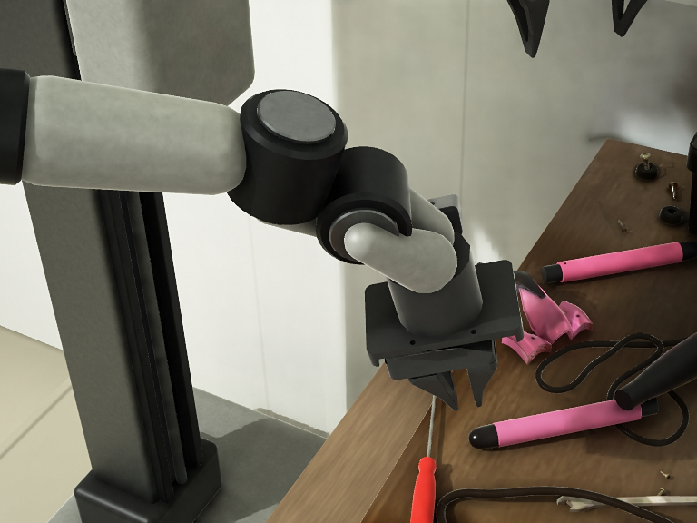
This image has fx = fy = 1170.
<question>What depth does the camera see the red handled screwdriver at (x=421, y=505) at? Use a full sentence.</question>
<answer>The distance from the camera to the red handled screwdriver at (x=421, y=505) is 85.4 centimeters.</answer>
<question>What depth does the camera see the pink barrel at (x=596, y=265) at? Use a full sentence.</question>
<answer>The distance from the camera to the pink barrel at (x=596, y=265) is 106.3 centimeters.</answer>
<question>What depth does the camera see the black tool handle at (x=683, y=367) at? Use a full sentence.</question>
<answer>The distance from the camera to the black tool handle at (x=683, y=367) is 92.7 centimeters.</answer>
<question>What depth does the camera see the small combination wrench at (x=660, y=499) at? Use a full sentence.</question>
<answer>The distance from the camera to the small combination wrench at (x=660, y=499) is 86.6 centimeters.</answer>
